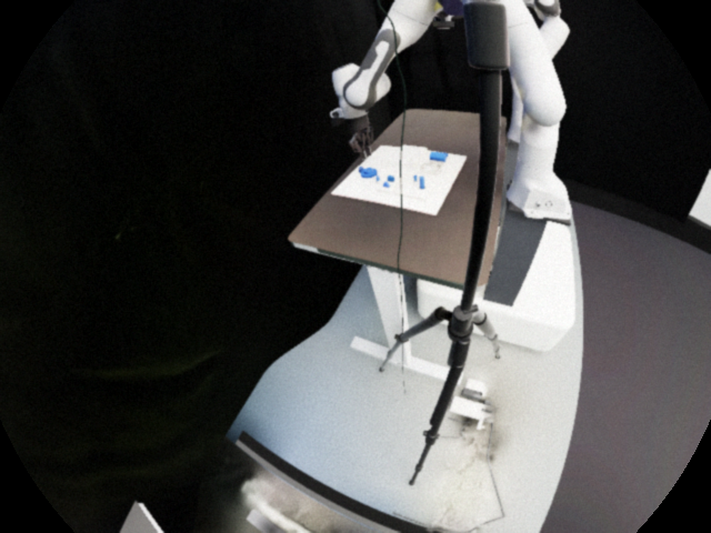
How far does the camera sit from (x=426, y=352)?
1321 mm

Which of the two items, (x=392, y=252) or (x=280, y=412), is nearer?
(x=392, y=252)

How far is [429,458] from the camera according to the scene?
0.97m

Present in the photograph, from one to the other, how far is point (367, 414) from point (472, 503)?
696 millimetres

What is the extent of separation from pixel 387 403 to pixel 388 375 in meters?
0.15

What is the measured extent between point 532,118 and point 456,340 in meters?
0.51

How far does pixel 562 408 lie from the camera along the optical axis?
914 mm

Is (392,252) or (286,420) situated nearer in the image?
(392,252)

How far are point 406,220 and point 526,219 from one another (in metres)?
0.38

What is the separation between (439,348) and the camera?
4.327ft

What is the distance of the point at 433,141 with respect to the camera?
1048 millimetres

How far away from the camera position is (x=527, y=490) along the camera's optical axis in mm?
722

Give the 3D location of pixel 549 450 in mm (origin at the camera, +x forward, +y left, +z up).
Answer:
(809, -918, -870)

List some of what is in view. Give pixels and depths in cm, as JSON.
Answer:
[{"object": "light stand", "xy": [488, 36], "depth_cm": 13.0}]

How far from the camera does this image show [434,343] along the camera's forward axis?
52.80 inches

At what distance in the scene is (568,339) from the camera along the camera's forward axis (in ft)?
3.69

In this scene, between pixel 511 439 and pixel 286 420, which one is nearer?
pixel 511 439

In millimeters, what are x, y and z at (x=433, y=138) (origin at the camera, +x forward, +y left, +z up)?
(1071, -353, 578)
